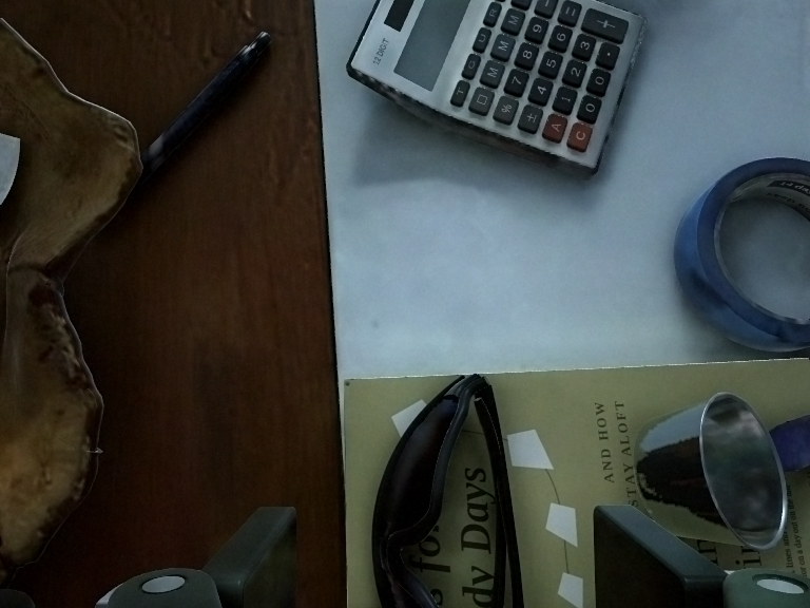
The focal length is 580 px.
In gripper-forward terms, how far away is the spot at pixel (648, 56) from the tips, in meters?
About 0.205m along the axis.
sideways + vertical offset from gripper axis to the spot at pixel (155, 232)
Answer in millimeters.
To center the spot at pixel (155, 232) on the tool axis, the gripper moves 140mm to the left and 101mm up.
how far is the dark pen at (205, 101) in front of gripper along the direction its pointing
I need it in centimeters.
That'd be 18.8cm.
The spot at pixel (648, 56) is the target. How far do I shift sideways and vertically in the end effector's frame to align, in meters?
Move the gripper 0.132m to the right and 0.207m up.
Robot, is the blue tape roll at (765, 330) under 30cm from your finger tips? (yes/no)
yes
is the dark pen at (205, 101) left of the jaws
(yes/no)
yes
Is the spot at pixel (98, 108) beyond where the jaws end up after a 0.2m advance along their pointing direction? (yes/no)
no
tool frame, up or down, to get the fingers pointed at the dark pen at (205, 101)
The gripper should go up.
